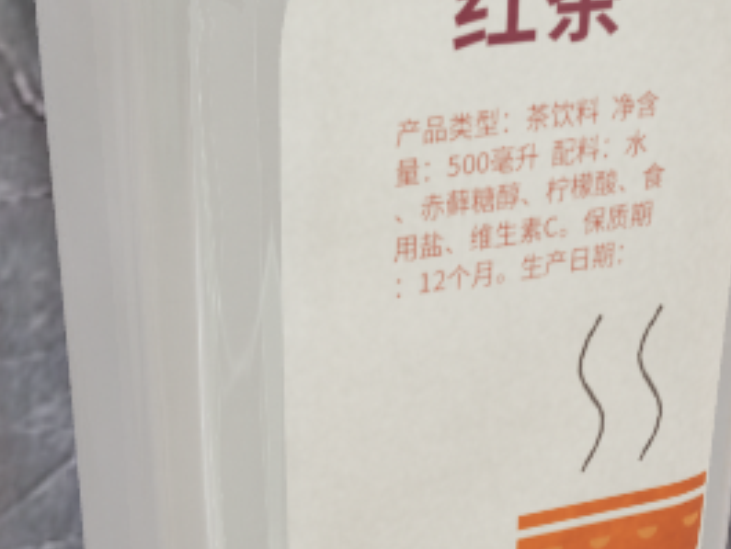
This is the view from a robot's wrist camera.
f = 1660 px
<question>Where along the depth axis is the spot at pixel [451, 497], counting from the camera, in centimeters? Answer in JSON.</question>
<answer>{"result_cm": 13.6}</answer>
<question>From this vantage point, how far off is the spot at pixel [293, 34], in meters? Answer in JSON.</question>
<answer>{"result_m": 0.116}</answer>
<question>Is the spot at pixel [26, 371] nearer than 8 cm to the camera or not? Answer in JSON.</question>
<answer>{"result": false}</answer>
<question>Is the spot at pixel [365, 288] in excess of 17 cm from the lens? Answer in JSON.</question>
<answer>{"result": false}</answer>
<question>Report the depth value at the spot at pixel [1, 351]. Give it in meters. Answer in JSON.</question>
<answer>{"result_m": 0.185}</answer>
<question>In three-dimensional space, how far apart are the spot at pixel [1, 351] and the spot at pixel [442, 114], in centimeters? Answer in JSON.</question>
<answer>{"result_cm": 8.0}</answer>
